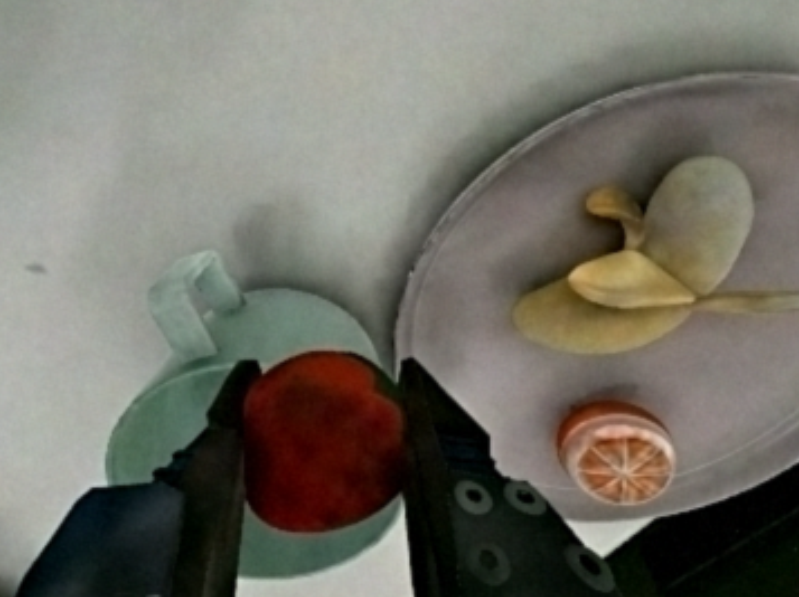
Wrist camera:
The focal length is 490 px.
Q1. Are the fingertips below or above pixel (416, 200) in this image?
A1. below

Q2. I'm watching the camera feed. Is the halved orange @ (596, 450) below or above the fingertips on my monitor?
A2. below

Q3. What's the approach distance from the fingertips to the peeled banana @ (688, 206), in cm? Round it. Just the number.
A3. 9

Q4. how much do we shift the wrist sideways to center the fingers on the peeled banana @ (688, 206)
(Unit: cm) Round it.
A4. 15 right

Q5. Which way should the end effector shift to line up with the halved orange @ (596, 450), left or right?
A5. right

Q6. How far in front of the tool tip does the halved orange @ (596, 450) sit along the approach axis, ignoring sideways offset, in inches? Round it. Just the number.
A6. 3

